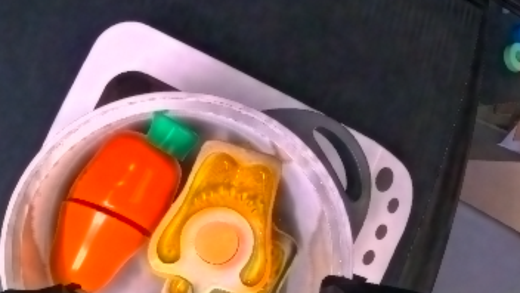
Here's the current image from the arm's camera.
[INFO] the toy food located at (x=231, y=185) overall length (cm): 5.6
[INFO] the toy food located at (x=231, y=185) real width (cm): 3.9
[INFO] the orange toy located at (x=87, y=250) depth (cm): 14.8
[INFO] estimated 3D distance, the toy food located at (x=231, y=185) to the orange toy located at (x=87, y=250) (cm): 5.8
